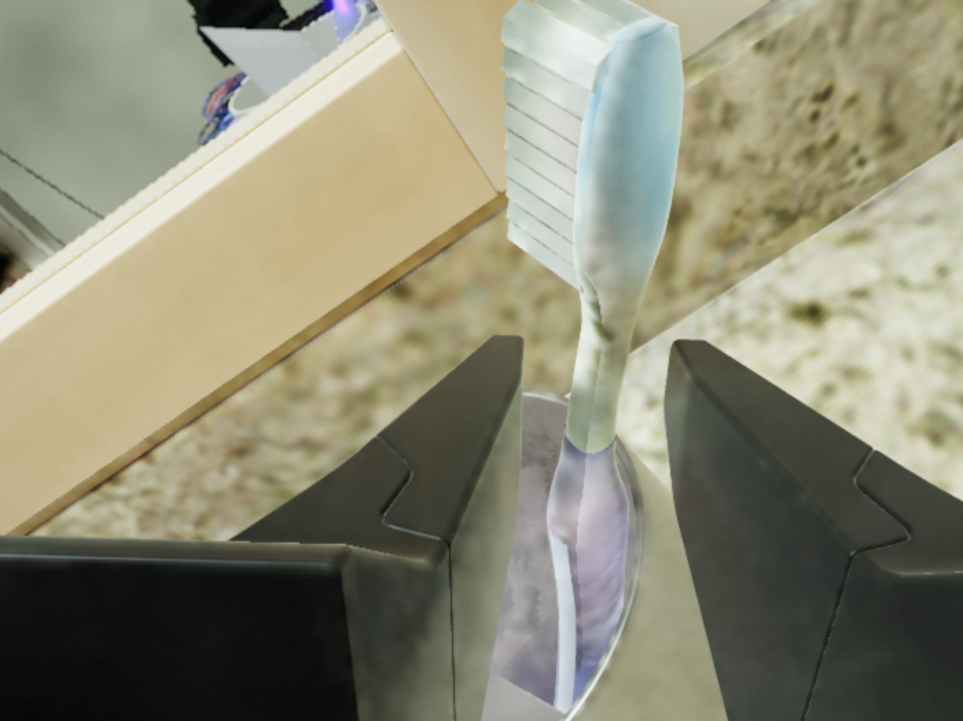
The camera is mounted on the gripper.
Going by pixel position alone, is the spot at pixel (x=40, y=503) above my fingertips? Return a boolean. false
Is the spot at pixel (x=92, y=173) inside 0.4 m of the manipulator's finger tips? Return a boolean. true
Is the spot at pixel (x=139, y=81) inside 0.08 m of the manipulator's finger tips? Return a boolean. false
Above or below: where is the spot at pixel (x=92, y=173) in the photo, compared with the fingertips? above
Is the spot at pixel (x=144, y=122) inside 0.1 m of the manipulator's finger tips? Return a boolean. false
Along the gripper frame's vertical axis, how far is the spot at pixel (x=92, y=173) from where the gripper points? down: 0.019 m
